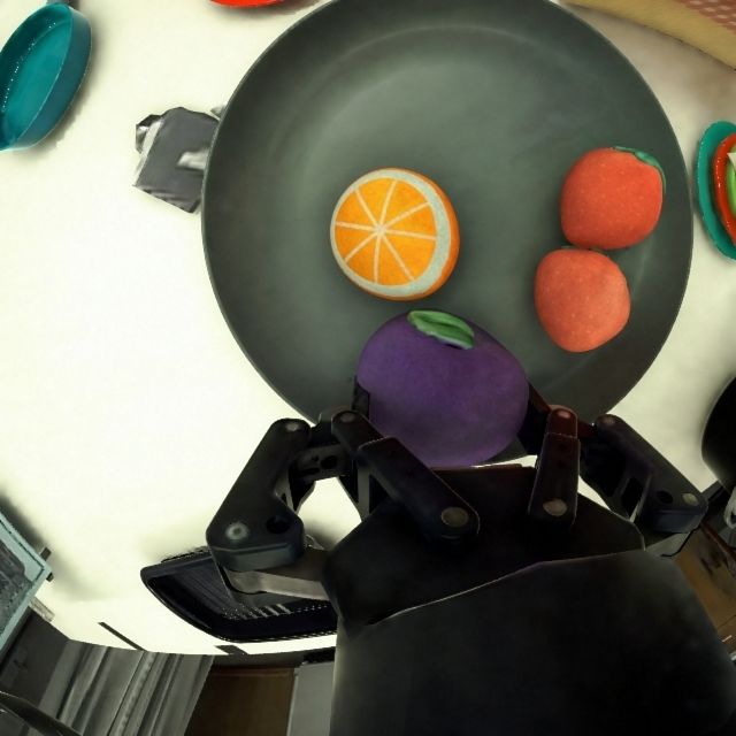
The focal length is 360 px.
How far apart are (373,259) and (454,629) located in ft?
0.412

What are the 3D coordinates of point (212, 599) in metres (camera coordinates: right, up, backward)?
(-0.177, -0.264, -0.324)

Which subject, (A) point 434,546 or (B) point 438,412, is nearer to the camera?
(A) point 434,546

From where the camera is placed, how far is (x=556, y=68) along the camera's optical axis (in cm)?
12.2

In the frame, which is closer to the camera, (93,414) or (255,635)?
(93,414)

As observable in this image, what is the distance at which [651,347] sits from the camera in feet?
0.517

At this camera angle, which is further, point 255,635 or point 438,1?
point 255,635

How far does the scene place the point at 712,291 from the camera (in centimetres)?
17.1

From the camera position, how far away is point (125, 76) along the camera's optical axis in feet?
0.435

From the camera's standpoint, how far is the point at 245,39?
13.0 centimetres

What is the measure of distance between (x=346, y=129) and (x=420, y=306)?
0.322 ft

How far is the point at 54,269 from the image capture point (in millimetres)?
183

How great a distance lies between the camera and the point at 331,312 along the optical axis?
186mm

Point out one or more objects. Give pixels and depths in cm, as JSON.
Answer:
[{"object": "red strawberry", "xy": [631, 193], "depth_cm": 11.0}, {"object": "orange", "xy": [377, 217], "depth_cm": 12.9}]

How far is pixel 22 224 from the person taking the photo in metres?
0.168

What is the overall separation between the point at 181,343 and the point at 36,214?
0.163 metres

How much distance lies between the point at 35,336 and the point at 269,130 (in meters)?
0.250

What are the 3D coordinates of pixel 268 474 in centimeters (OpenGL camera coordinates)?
(-2.7, -2.9, -9.3)
